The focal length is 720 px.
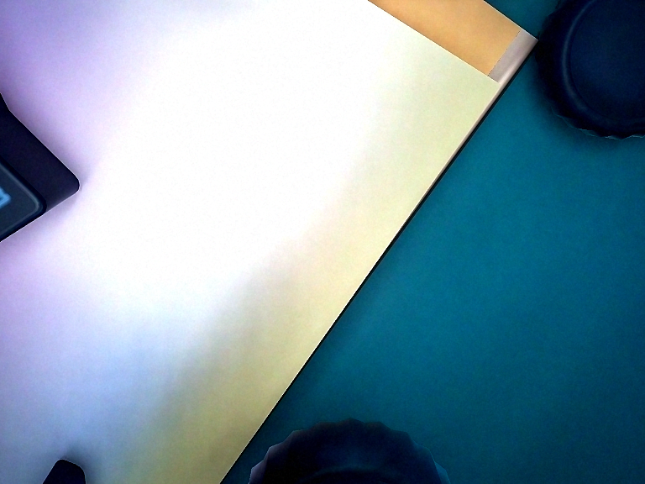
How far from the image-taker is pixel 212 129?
145mm

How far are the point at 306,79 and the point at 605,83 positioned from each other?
0.058 meters

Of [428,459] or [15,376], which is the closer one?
[428,459]

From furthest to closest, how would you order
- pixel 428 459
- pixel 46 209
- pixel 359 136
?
pixel 359 136
pixel 46 209
pixel 428 459

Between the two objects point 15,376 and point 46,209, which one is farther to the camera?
point 15,376

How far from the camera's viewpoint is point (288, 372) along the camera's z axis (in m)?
0.157

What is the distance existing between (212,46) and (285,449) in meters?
0.080

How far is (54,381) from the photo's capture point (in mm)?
157

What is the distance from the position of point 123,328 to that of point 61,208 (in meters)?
0.028

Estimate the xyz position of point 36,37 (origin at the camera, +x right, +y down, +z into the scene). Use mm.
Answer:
(-56, -40, 141)

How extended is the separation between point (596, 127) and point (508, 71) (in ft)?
0.069

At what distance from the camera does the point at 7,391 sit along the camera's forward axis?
0.517 ft

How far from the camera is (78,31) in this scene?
0.462 feet

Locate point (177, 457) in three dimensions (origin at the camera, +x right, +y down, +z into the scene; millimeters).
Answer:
(-32, 48, 161)

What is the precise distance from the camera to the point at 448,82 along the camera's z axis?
0.471 ft

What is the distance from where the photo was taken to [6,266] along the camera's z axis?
0.151 meters

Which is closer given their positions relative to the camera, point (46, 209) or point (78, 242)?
point (46, 209)

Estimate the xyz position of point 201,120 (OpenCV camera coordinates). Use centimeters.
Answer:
(-2.4, -2.4, 14.5)

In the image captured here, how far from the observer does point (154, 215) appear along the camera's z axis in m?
0.149

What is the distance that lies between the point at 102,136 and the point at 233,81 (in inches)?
1.13

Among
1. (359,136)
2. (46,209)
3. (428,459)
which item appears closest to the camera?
(428,459)

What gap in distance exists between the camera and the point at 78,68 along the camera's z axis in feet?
0.467

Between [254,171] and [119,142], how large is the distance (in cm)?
2.8
